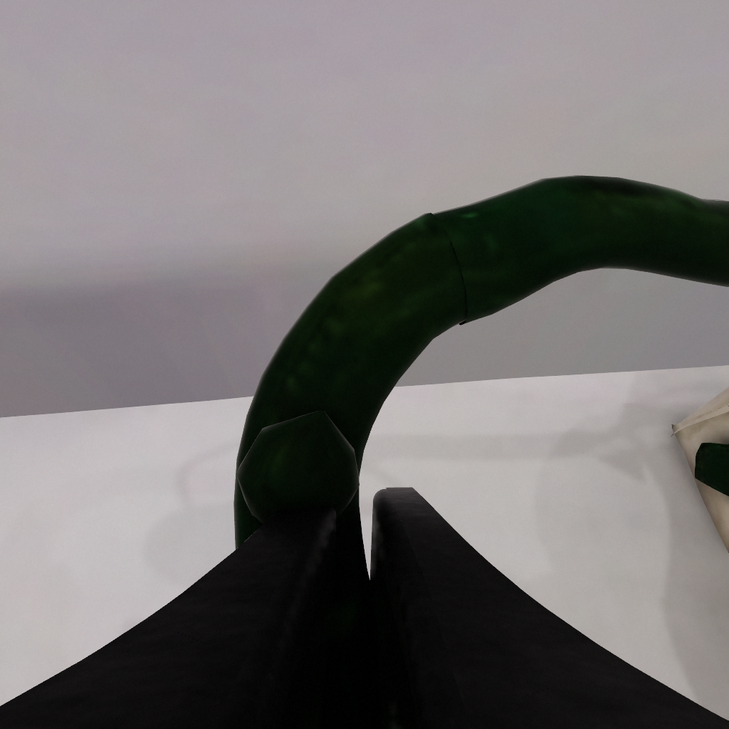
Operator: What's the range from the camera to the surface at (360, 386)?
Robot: Close to 2.8 inches.
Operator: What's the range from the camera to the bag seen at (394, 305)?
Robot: Close to 2.8 inches.
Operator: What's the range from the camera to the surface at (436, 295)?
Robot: Close to 2.9 inches.
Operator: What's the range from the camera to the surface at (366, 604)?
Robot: Close to 2.7 inches.
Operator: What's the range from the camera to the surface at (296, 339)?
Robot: Close to 2.8 inches.
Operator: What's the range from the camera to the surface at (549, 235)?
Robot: Close to 2.9 inches.
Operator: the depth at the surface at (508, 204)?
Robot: Approximately 2.9 inches.
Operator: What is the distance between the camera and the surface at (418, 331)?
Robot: It's about 2.9 inches away.
